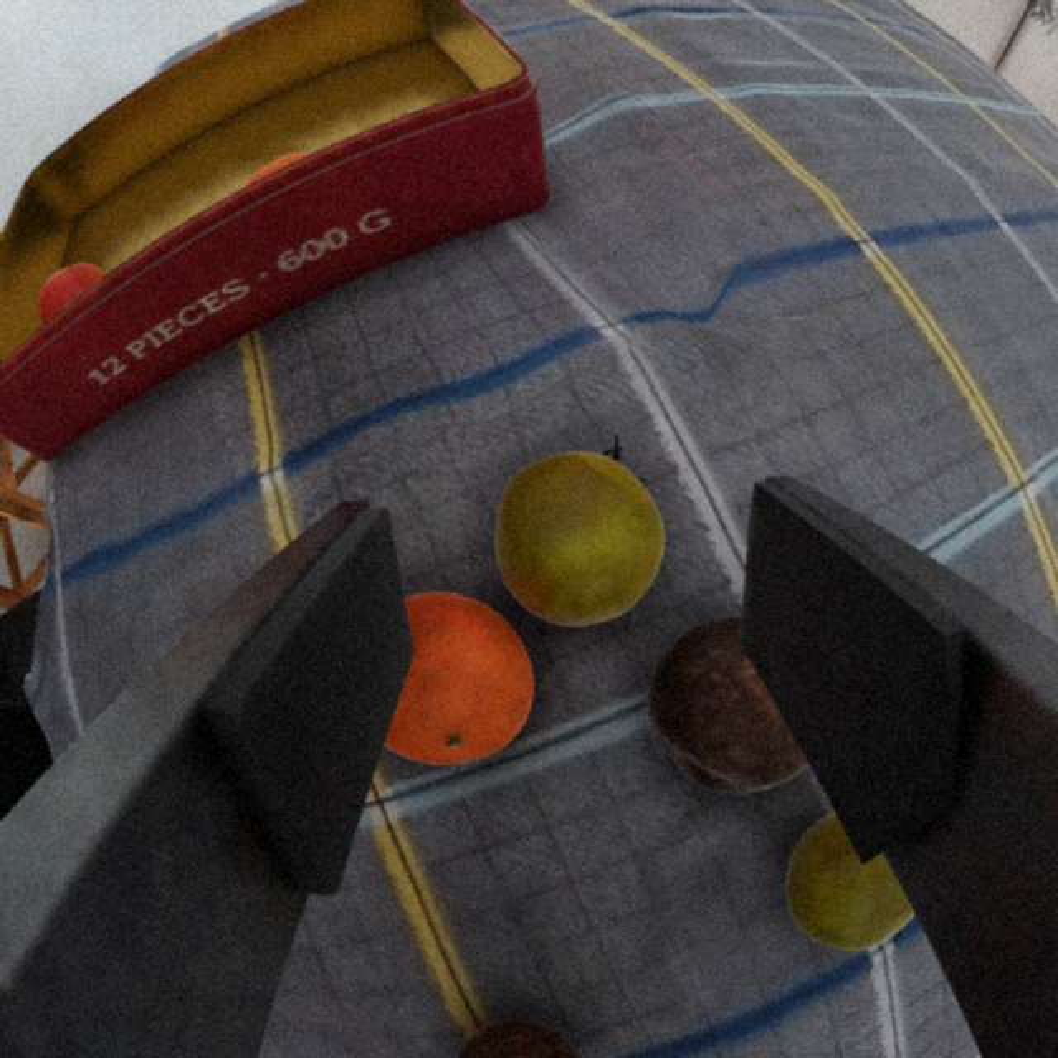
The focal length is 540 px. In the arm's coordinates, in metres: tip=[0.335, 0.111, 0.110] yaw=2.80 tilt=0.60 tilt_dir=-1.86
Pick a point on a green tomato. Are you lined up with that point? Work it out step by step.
Green tomato: pixel (605, 541)
Spot straight below the gripper: (573, 599)
Error right in the picture ≈ 0.007 m
Error up in the picture ≈ 0.010 m
Picture right, in the arm's axes = (cos(yaw), sin(yaw)) = (cos(2.80), sin(2.80)) = (-0.942, 0.335)
Picture up, in the arm's axes = (-sin(yaw), cos(yaw)) = (-0.335, -0.942)
Move = error right × picture right + error up × picture up = 0.007 × (-0.942, 0.335) + 0.010 × (-0.335, -0.942) = (-0.010, -0.007) m
Goal = tip + move = (0.335, 0.111) + (-0.010, -0.007) = (0.325, 0.104) m
Length of the move = √((-0.010)² + (-0.007)²) = 0.012 m
Lined up (within 0.02 m)? 0.012 < 0.02, so yes
